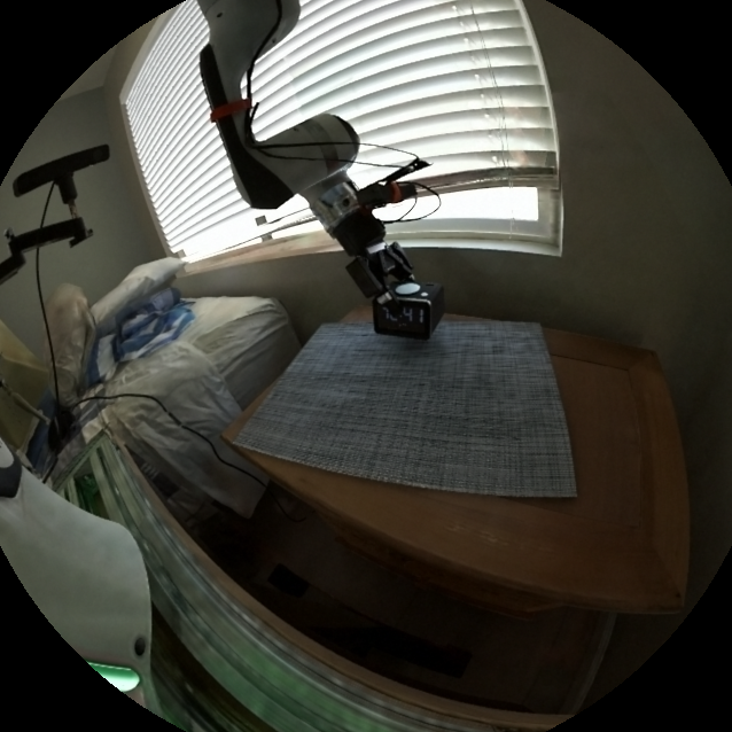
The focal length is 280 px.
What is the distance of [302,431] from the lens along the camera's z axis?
367 mm

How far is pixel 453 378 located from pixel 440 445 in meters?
0.12

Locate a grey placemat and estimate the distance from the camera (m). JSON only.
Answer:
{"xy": [349, 415], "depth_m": 0.376}

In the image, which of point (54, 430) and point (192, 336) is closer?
point (54, 430)

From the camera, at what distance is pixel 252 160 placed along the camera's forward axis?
0.25m

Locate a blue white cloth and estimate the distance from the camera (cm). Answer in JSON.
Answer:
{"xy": [178, 320], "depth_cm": 82.3}

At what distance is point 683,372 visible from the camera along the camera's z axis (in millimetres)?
325

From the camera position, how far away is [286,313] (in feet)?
2.61

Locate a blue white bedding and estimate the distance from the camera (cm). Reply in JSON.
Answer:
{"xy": [99, 364], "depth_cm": 63.0}

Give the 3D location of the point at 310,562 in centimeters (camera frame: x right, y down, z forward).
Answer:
(-18.3, 64.6, 75.3)

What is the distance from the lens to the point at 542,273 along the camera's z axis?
1.454ft

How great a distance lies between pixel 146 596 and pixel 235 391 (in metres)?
0.62

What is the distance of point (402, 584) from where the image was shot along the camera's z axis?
0.65 m

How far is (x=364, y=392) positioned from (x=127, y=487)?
12.67 inches

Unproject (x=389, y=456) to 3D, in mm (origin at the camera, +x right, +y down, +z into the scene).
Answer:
(27, 103, 310)

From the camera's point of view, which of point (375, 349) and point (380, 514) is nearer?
point (380, 514)

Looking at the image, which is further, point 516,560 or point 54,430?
point 54,430

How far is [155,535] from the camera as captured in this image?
0.13 m

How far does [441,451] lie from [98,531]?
31.7 cm

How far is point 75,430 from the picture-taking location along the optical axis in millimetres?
433
